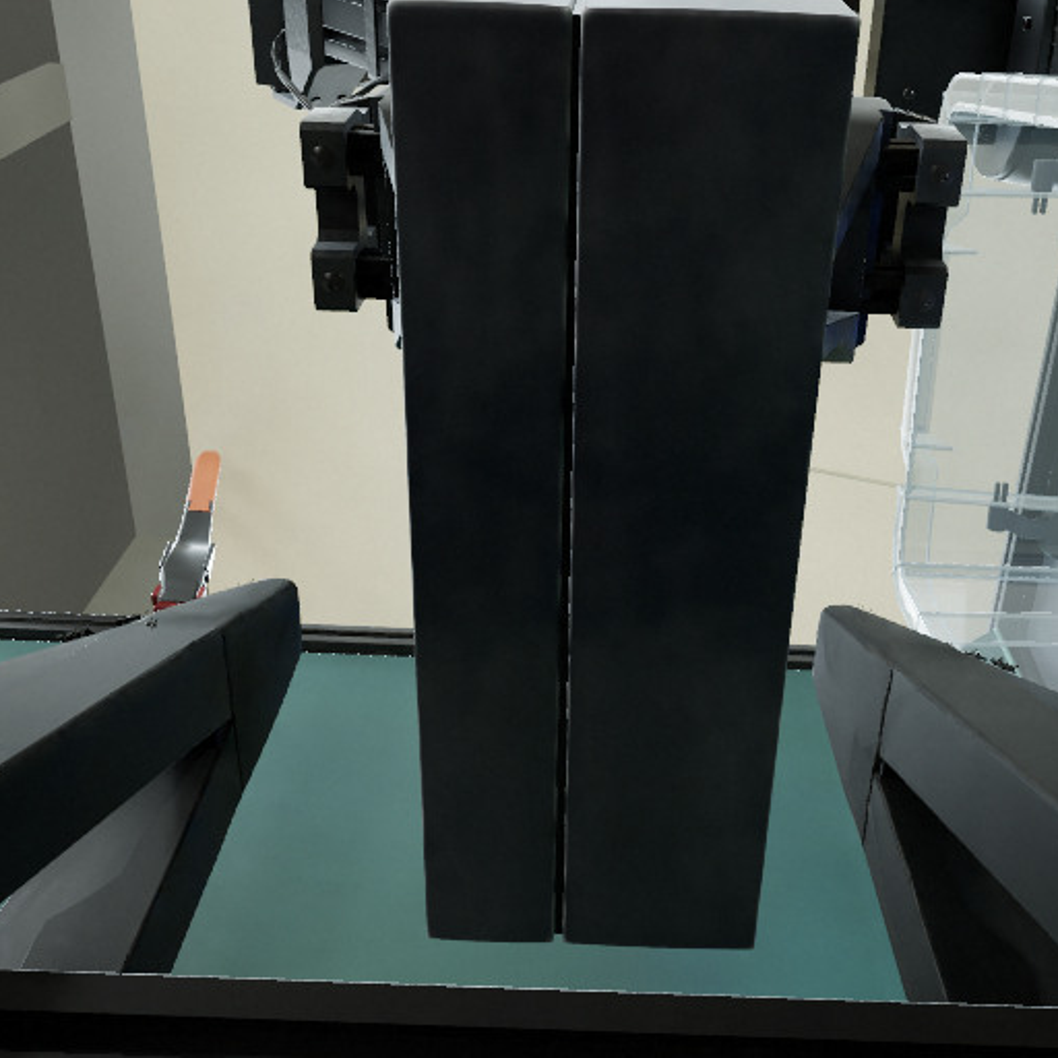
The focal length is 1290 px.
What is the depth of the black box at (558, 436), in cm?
16.2
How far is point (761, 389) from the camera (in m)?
0.159
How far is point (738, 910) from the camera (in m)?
0.200
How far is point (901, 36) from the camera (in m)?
0.557
